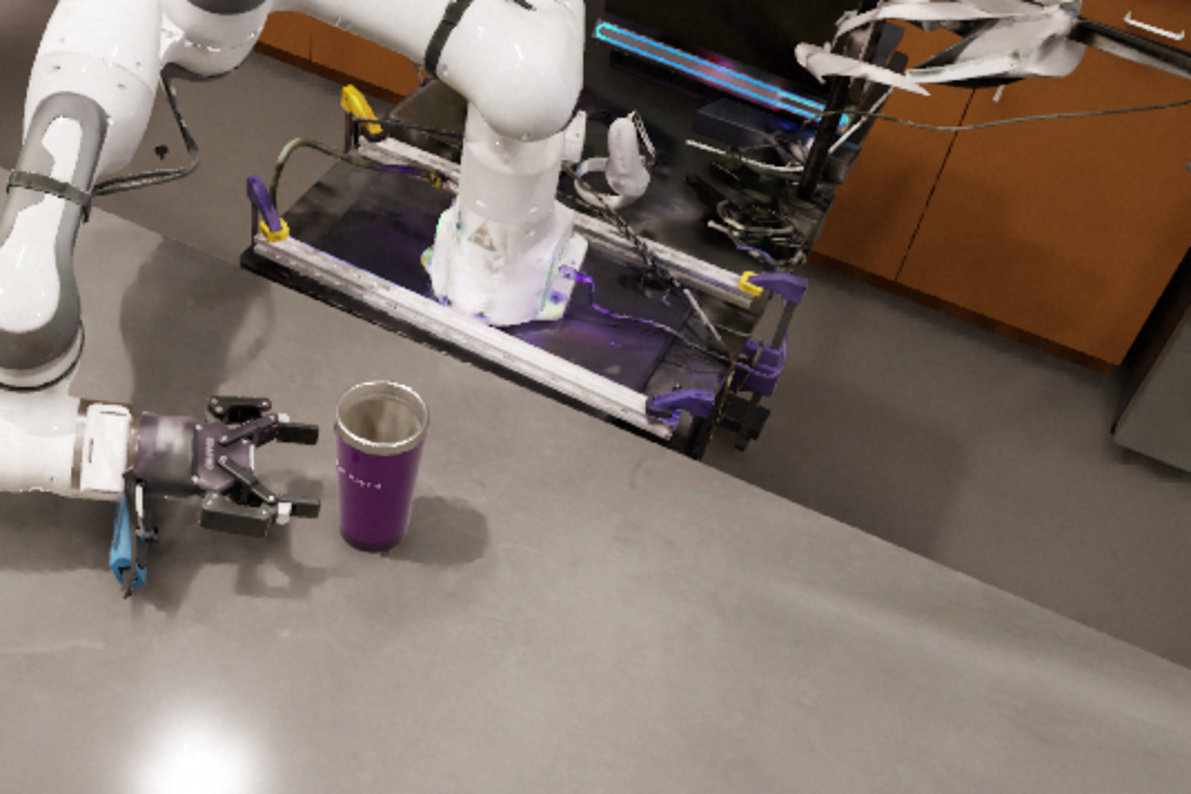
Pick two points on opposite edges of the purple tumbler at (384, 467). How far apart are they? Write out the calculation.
Actual size ≈ 7.5 cm
Edge pixels: (336, 467), (420, 467)
Size in the image = 420 - 336 = 84 px
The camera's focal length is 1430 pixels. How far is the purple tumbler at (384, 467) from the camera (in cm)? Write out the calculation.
Depth = focal length * actual size / size in the image = 1430 * 7.5 / 84 = 127.7 cm
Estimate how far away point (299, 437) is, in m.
1.33
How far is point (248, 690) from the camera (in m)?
1.24
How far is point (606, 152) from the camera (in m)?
2.00
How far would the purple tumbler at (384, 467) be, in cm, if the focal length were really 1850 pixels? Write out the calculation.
Depth = focal length * actual size / size in the image = 1850 * 7.5 / 84 = 165.2 cm
